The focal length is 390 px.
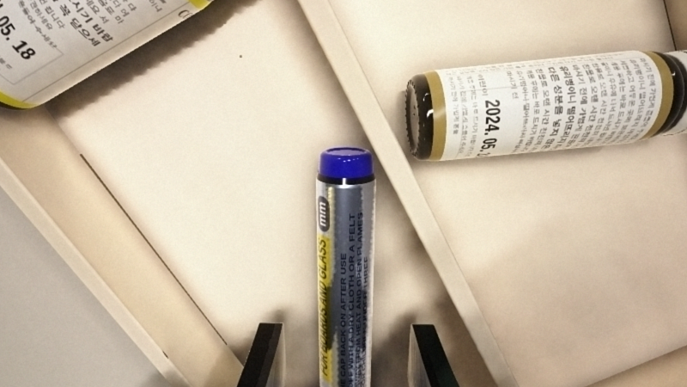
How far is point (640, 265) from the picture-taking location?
0.436 ft

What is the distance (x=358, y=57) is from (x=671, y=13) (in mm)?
87

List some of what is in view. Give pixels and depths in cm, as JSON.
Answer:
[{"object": "marker", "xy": [355, 230], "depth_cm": 10.8}]

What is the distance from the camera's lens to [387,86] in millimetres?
114

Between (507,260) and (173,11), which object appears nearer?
(173,11)

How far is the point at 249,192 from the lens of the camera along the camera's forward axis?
123 mm

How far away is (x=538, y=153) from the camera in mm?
121

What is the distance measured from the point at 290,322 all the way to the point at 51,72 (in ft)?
0.334

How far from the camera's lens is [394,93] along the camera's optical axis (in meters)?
0.115

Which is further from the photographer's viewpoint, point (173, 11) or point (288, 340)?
point (288, 340)

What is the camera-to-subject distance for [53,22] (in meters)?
0.085

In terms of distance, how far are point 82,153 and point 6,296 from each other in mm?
64

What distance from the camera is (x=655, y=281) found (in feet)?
0.443

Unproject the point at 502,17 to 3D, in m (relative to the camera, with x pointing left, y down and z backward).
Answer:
(-0.044, -0.049, -0.109)

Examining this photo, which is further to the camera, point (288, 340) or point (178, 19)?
point (288, 340)

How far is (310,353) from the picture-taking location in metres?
0.142

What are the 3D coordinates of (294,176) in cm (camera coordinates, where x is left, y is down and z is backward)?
(1.6, -0.5, -12.2)

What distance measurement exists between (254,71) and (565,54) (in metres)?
0.090
